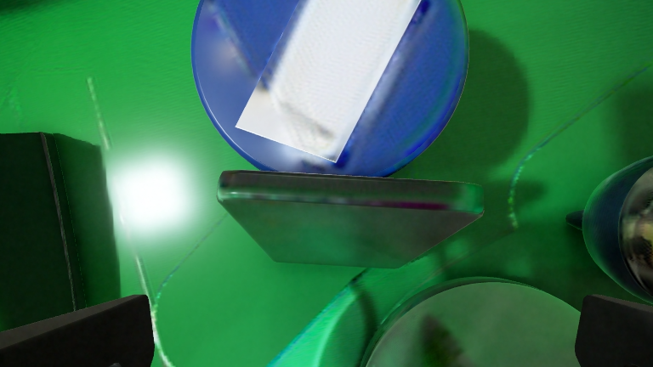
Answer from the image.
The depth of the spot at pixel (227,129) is 5.7 inches.
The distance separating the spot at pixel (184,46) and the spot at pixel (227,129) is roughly 6.8 inches.
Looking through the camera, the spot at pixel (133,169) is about 11.5 inches away.
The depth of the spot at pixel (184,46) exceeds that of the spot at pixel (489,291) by 1.8 inches.
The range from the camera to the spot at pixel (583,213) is 10.6 inches.
